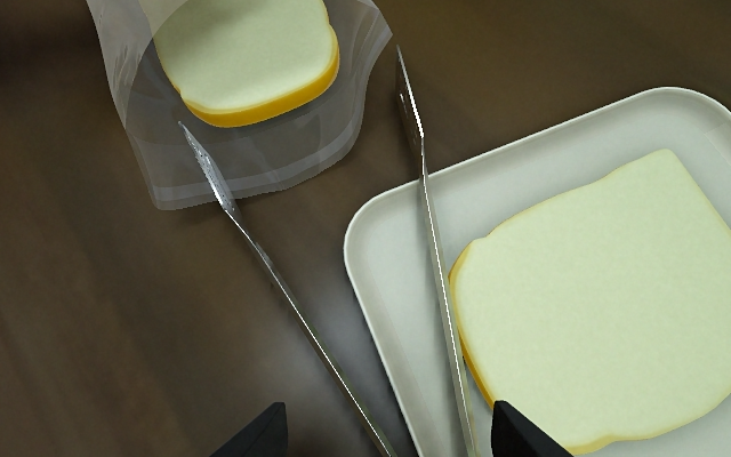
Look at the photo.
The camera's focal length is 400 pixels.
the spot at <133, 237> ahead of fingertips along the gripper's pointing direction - 11.6 cm
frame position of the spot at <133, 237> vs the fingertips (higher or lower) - higher
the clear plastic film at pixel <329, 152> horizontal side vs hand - left
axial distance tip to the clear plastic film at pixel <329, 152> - 14.1 cm
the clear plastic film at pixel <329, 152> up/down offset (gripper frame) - 5.4 cm up
